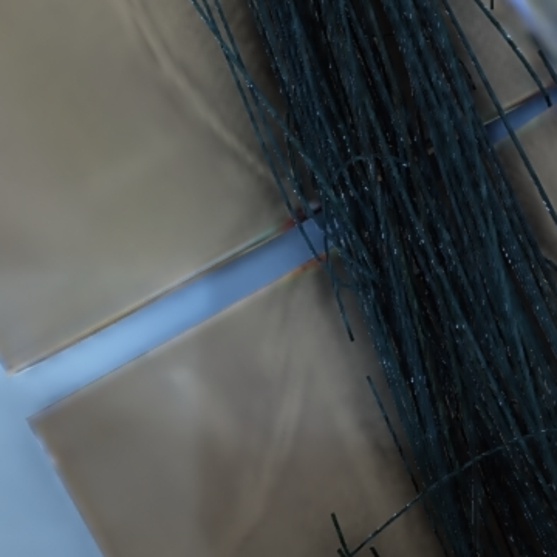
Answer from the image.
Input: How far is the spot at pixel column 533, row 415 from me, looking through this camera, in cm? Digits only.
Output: 11.1
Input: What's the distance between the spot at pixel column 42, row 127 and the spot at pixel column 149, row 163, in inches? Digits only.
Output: 1.1
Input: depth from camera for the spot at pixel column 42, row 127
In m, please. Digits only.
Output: 0.141
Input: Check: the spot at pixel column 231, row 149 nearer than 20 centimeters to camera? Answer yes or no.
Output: Yes
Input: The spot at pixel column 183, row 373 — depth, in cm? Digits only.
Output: 13.2
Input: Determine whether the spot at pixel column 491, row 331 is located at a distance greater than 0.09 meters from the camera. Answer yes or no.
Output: Yes
